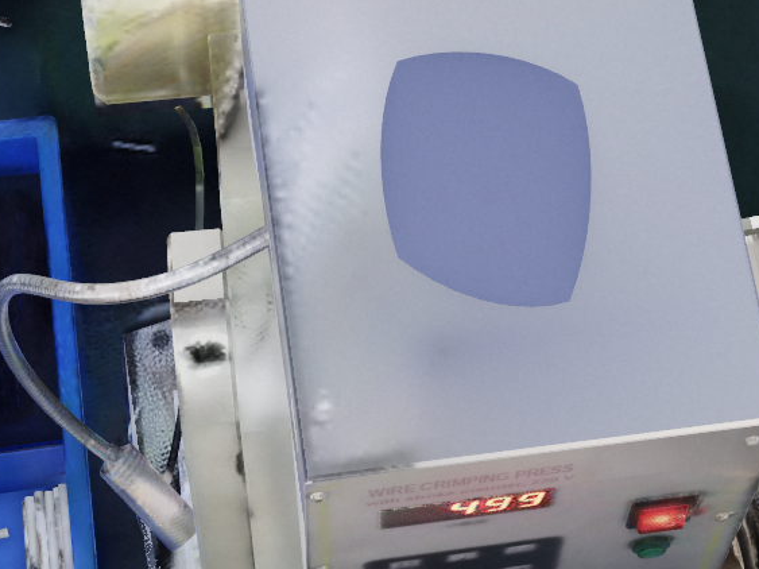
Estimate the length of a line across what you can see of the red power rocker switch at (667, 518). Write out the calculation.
Physical span ≈ 1.9 cm
Edge pixels: (637, 522), (685, 516)
Span in the image = √((685 − 637)² + (522 − 516)²) = 48 px
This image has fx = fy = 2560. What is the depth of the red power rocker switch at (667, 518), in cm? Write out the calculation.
Depth = focal length × physical span ÷ span in the image = 2560 × 1.9 ÷ 48 = 101.3 cm
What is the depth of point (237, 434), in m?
1.040
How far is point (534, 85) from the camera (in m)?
1.004
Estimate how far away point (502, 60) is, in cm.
101.1
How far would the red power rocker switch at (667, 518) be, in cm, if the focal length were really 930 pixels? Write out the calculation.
Depth = focal length × physical span ÷ span in the image = 930 × 1.9 ÷ 48 = 36.8 cm
